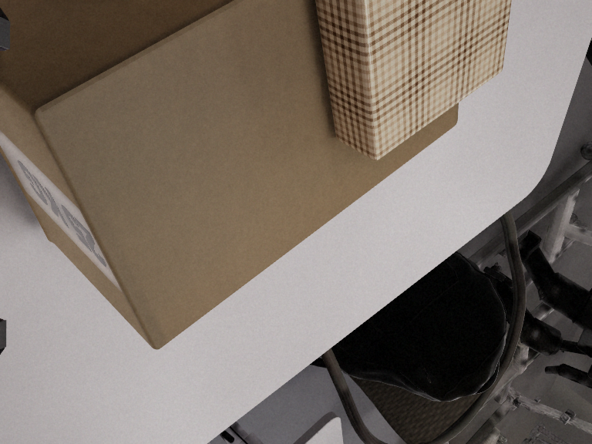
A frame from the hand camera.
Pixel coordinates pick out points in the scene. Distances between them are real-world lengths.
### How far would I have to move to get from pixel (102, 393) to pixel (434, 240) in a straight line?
Just about 42 centimetres.

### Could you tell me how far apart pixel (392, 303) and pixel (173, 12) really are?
They're about 122 centimetres apart.

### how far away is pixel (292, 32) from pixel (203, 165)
Straight line: 7 centimetres.

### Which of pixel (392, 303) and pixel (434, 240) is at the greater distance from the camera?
It would be pixel (392, 303).

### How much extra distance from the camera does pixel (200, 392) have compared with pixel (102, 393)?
Around 10 centimetres deeper.

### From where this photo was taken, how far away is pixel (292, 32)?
Approximately 28 centimetres.

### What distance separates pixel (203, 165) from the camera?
Pixel (203, 165) sits about 28 centimetres away.

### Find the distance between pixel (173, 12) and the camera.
Approximately 25 centimetres.

